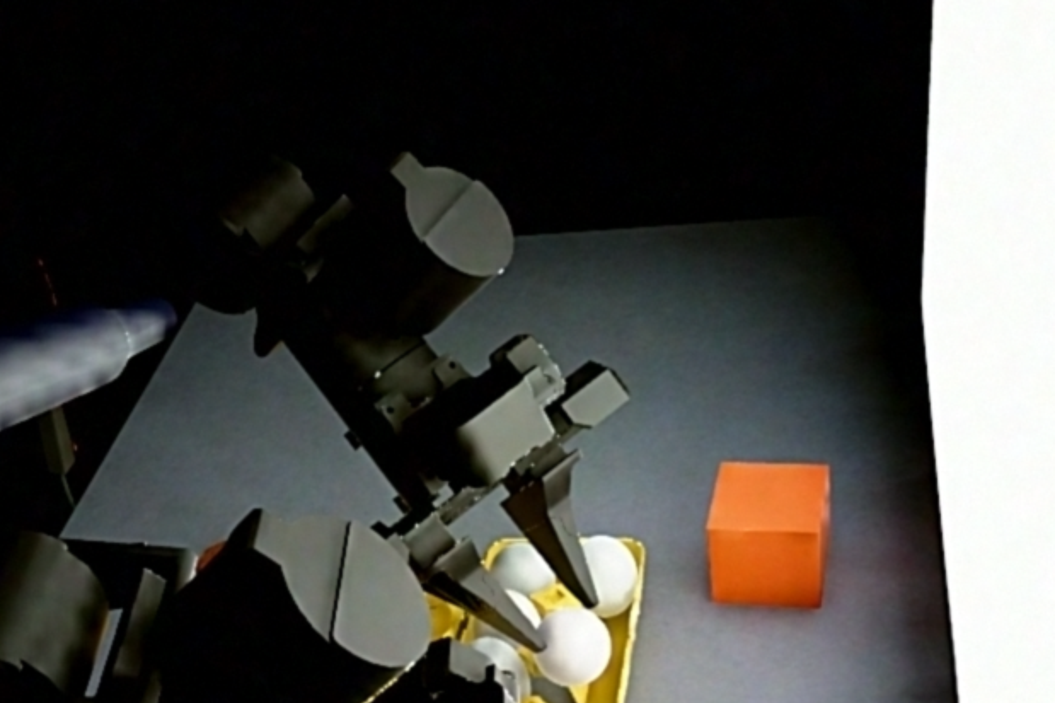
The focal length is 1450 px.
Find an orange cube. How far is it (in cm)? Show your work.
Position in the image: (789, 536)
Endpoints: (766, 605), (770, 464)
Size in pixels = √((770 - 766)² + (605 - 464)²) = 141 px
Real size ≈ 8.0 cm
Depth = focal length · real size / size in pixels = 1450 · 8.0 / 141 = 82.3 cm
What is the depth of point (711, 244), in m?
1.14
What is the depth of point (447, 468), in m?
0.67
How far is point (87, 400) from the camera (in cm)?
201.5
